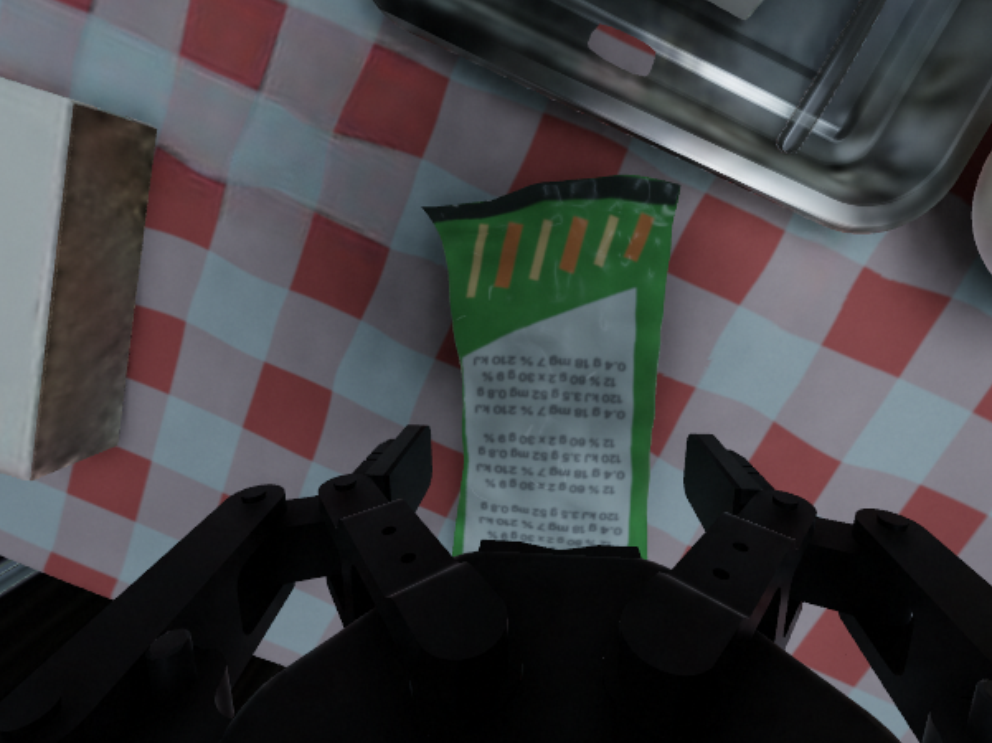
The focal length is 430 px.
Estimate the distance between the fingertips and the green snack bag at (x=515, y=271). I need it in millimetres. Don't use digits.
Sixty-eight millimetres
How far must I translate sideways so my jaws align with point (x=944, y=10) (millimetres)? Don't use digits.
Right by one hundred fifty-two millimetres
Sideways distance, fingertips to point (x=71, y=385) (millimetres)? Don't use digits.
Left by two hundred nineteen millimetres
Tell me how much farther the gripper must advance to line up with point (x=71, y=385). I need it in millimetres. Don't use digits.
Thirty-four millimetres
Given the gripper's current pointing direction, how far ahead of the fingertips is point (x=944, y=10) (millimetres)? Don't use digits.
Sixty-three millimetres
